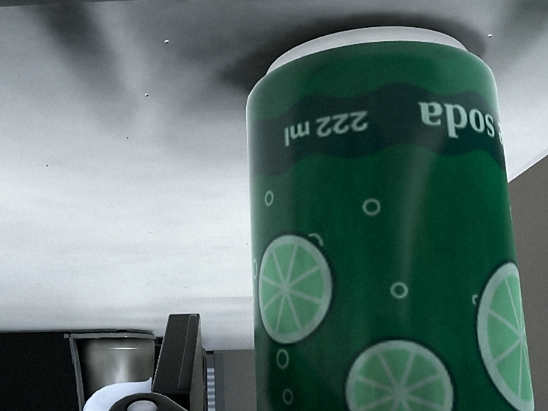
* **the green soda can @ <357, 284> camera depth:** 0.137 meters
* **the surface at <39, 343> depth estimate:** 1.012 meters
* **depth at the surface at <29, 1>:** 0.127 meters
* **depth margin the surface at <520, 58> over the surface at <393, 247>:** 0.038 meters
* **the surface at <512, 44> depth:** 0.168 meters
